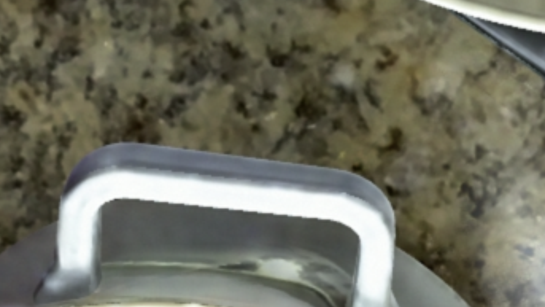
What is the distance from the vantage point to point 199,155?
0.842 feet

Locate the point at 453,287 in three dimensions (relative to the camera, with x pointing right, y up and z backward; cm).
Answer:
(6.2, -4.6, -36.9)

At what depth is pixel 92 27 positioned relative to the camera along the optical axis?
0.35m

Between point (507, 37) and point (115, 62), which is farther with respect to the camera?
point (115, 62)

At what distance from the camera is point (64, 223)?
25.2 centimetres

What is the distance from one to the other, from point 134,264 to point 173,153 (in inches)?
1.48

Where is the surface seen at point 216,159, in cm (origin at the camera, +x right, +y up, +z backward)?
(-1.3, -0.2, -25.5)

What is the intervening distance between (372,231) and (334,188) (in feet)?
0.04

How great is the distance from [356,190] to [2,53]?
15.4 centimetres

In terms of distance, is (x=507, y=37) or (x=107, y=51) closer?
(x=507, y=37)

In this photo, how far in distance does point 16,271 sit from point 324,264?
0.280ft

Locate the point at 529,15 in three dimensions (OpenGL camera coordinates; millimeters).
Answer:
(51, 27, -214)

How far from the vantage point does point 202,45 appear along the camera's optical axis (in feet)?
1.14

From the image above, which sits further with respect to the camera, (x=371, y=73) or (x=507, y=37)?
(x=371, y=73)

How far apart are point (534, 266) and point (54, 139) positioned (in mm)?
167

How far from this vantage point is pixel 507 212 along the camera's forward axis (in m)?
0.36

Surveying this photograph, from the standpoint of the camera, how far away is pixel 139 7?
34.5cm

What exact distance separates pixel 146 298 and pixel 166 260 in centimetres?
2.7

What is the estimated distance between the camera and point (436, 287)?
1.091 ft

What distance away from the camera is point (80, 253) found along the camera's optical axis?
0.26m

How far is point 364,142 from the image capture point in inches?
13.97
